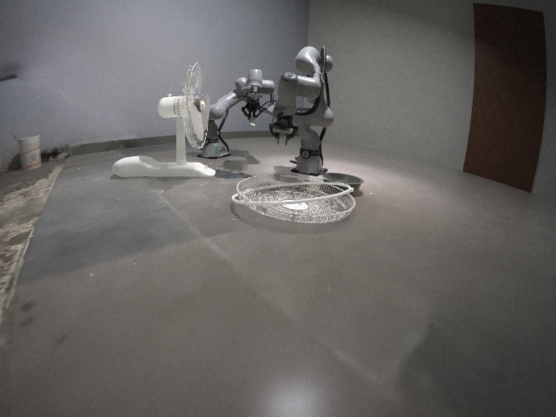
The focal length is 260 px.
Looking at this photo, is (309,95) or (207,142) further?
(207,142)

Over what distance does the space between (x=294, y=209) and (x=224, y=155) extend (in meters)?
1.177

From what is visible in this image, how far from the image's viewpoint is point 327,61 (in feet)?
4.211

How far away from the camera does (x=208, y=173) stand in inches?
54.33

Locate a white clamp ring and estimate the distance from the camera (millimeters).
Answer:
(333, 195), 843 millimeters

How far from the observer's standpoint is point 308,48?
120.3 cm

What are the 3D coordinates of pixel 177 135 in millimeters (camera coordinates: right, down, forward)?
(-532, -385, 1299)

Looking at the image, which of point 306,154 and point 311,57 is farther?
point 306,154

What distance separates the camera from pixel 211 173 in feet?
4.571

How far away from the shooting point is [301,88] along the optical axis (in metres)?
1.065

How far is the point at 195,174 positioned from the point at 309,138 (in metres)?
0.675

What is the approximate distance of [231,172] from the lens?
150.1 centimetres

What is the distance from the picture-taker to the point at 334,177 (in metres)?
1.372

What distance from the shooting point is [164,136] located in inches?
104.57

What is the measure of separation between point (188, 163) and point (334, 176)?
0.799 metres

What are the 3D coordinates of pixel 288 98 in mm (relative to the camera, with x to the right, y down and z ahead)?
(45, -457, 1035)

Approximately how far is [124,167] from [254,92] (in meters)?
0.831
